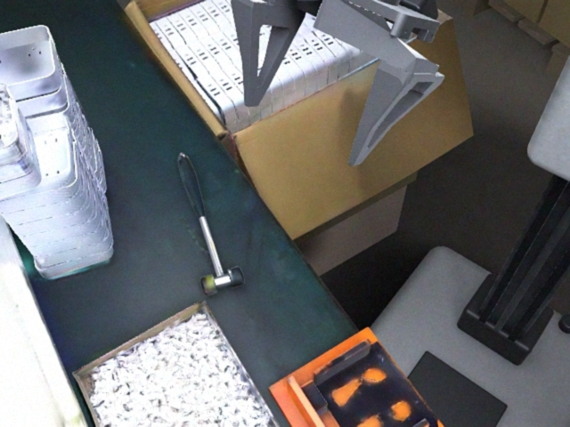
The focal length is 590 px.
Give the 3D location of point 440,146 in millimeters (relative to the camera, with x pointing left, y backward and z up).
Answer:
(-309, -1182, 134)

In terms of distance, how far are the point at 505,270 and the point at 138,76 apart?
0.78m

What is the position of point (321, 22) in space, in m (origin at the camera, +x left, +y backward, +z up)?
(-0.022, -0.356, 0.115)

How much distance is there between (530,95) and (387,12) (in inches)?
76.62

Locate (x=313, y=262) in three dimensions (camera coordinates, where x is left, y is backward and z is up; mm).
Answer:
(-78, -1602, -133)

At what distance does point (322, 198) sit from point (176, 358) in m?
0.45

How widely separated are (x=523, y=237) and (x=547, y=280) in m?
0.09

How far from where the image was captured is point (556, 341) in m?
1.34

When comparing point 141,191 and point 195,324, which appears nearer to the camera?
point 195,324

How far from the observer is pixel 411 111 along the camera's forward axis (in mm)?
1153

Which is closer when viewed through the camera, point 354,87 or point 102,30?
point 354,87

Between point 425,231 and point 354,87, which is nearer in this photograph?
point 354,87

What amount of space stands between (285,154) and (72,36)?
49.6 centimetres

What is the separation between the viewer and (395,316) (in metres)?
1.39

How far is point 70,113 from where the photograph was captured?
2.502 feet

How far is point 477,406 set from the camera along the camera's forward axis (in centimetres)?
125.2

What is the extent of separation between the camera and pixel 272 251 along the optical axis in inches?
34.11

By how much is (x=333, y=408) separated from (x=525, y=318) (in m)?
0.61

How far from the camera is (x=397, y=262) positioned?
67.05 inches

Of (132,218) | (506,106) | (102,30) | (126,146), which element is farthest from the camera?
(506,106)

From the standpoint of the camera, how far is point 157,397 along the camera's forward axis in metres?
0.72

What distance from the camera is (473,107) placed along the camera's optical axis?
6.745ft

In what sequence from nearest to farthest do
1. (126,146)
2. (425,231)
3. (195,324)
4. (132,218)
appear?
(195,324), (132,218), (126,146), (425,231)
